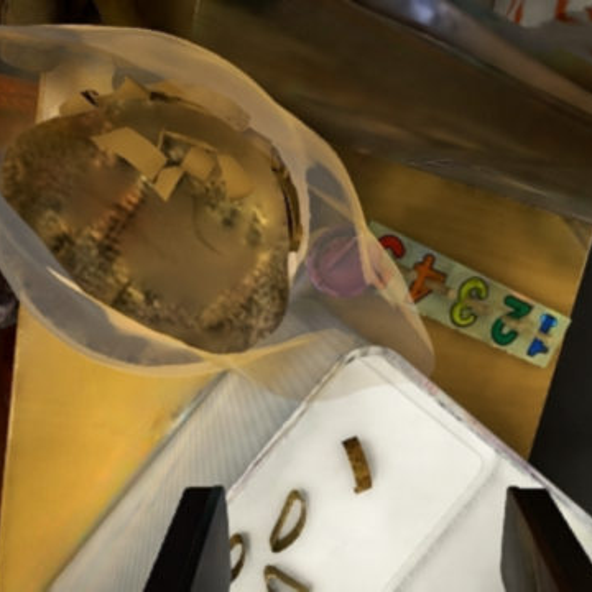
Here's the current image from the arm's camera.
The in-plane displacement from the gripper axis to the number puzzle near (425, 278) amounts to 6.5 cm right and 3.1 cm down.
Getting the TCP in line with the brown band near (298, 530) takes 3.7 cm left and 23.8 cm down.
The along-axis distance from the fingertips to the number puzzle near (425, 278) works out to 31.6 cm.
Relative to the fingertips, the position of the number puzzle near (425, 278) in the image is higher.
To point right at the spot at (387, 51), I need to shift 0.8 cm right and 9.5 cm up.
